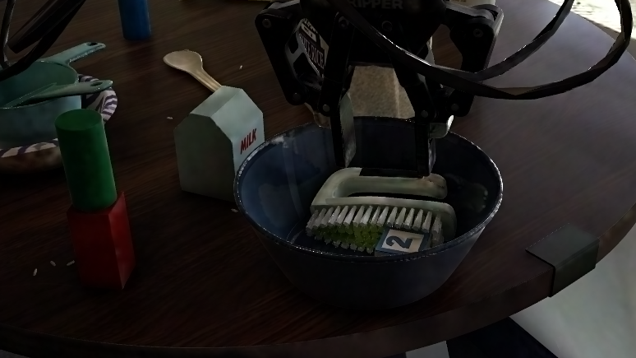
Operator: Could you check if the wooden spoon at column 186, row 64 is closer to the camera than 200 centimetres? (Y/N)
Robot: Y.
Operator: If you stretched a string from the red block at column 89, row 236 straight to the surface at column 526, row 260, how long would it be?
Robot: 29.5 centimetres.
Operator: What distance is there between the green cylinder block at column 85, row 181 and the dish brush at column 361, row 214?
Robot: 18.4 centimetres.
